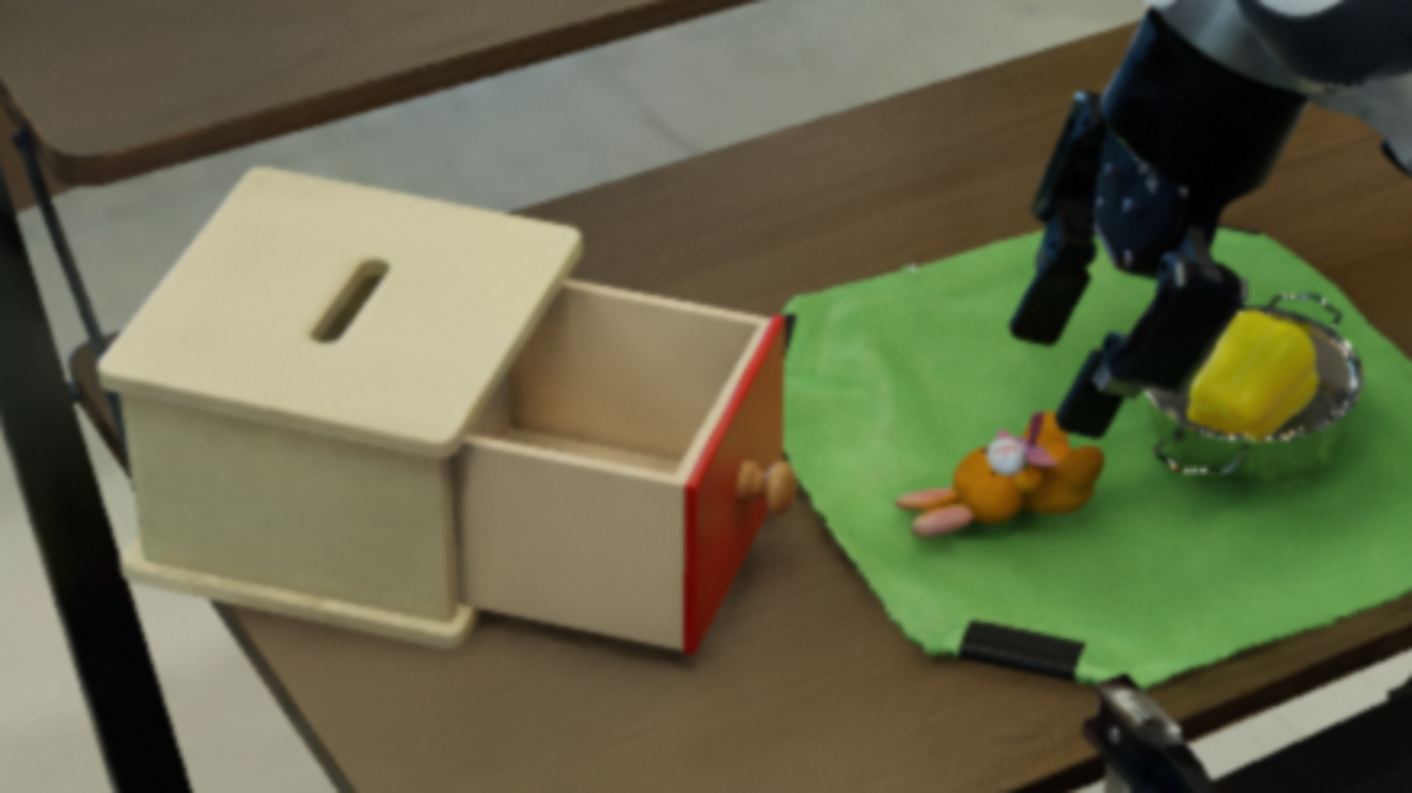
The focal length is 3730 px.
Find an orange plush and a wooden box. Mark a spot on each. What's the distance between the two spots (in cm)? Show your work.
Orange plush: at (990, 499), depth ≈ 156.2 cm
Wooden box: at (364, 422), depth ≈ 144.6 cm
Difference in the image plane ≈ 23.9 cm
Depth difference = 156.2 − 144.6 = 11.6 cm
Straight-line distance = √(difference in the image plane² + depth difference²) = √(23.9² + 11.6²) = 26.6 cm
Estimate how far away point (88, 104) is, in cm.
158.3
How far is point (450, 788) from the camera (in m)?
1.440
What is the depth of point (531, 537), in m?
1.482
